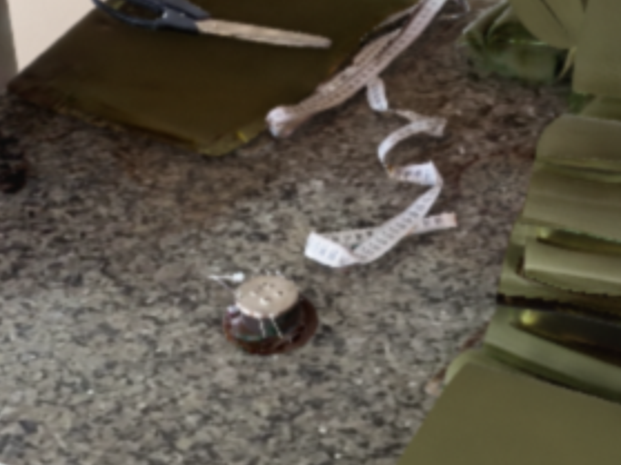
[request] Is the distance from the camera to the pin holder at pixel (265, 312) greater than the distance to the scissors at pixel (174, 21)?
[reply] nope
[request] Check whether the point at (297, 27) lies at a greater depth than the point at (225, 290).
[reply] yep
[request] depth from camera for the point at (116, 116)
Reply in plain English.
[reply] About 1.76 metres.
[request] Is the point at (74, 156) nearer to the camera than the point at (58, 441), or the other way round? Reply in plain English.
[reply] The point at (58, 441) is nearer.
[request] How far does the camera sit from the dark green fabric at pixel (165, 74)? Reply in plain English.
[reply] That's 1.81 metres.
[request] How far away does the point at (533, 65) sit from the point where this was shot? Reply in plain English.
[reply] The depth is 1.78 metres.
